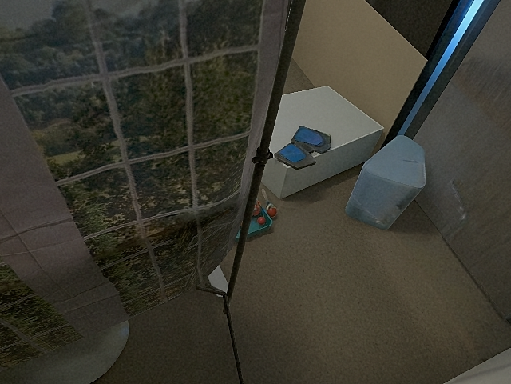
How wide is the blue-grey bin at (385, 189) from the gripper's point of view? I need it in meters. Digits only.
=> 0.30
longest dimension the blue-grey bin at (385, 189)
I need it in meters. Digits only.
=> 0.49
Tell me the distance from the viewpoint to the blue-grey bin at (385, 189). I need it in meters. Digits only.
=> 1.81
